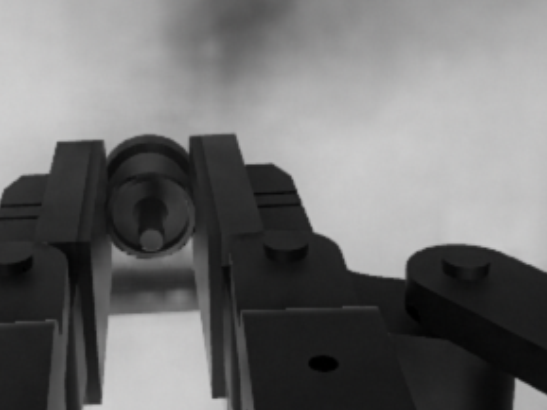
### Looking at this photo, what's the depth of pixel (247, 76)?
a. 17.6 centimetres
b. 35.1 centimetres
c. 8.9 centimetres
a

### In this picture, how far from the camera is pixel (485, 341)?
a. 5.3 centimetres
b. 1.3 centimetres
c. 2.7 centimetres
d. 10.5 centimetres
d

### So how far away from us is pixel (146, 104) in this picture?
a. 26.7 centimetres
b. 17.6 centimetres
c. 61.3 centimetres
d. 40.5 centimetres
b

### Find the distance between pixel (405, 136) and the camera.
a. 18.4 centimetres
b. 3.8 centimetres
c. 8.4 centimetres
a

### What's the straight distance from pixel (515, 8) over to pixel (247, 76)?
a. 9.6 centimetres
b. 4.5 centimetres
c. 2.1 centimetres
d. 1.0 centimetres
b

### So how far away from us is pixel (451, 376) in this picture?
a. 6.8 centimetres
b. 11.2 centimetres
b

